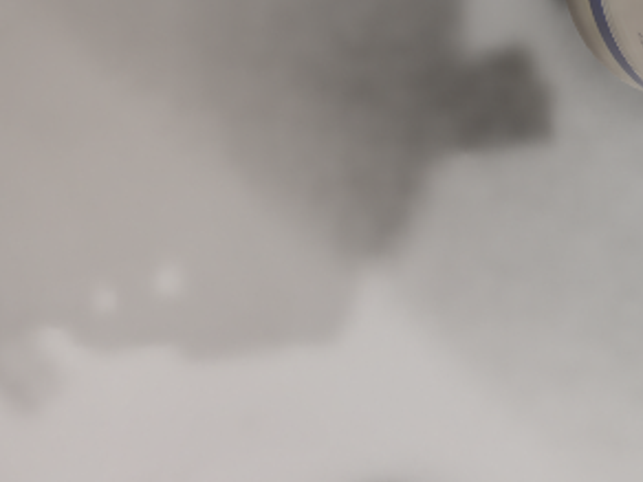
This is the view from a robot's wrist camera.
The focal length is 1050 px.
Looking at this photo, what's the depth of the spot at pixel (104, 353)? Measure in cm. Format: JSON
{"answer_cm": 17.0}
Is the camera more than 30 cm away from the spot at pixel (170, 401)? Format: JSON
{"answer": false}
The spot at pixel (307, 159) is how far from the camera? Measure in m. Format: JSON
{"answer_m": 0.169}
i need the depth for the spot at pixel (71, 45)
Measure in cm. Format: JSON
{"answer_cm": 15.6}
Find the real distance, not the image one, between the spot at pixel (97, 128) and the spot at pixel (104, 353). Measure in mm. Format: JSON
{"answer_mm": 37}
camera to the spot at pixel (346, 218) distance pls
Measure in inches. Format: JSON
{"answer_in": 6.8}
